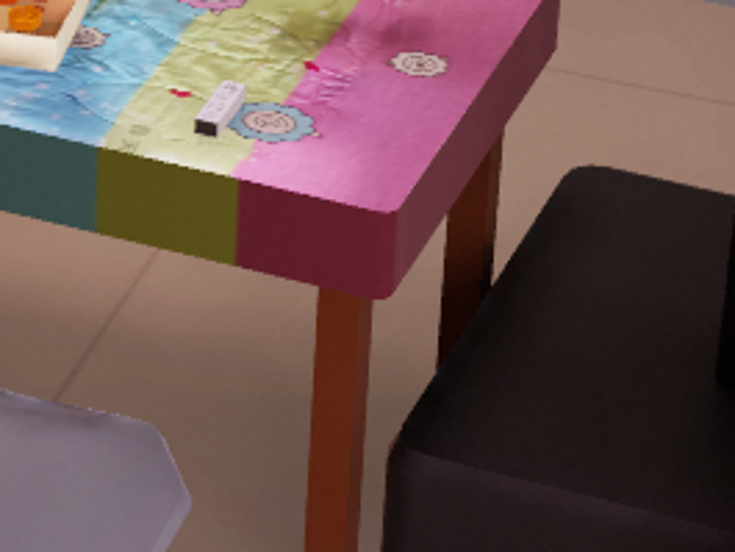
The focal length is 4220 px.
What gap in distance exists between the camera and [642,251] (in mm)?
4131

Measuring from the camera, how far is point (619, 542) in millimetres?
3795

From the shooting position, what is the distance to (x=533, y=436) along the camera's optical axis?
151.61 inches

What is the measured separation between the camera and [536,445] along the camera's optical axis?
384.0cm

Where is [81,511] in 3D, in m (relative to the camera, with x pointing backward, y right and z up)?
(-3.467, -0.235, -0.194)

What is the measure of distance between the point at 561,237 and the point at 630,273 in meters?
0.09

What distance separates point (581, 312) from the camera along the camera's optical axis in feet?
13.23

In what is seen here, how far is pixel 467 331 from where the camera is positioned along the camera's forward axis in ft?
13.15

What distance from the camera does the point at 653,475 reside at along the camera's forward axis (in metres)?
3.81

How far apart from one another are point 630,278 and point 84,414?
706mm

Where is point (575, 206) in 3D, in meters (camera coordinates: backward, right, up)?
(-4.195, 0.207, 0.069)

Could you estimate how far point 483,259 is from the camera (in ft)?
13.79

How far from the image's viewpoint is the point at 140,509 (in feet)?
11.42

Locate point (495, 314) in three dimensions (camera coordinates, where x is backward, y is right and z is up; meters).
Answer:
(-4.021, 0.121, -0.037)
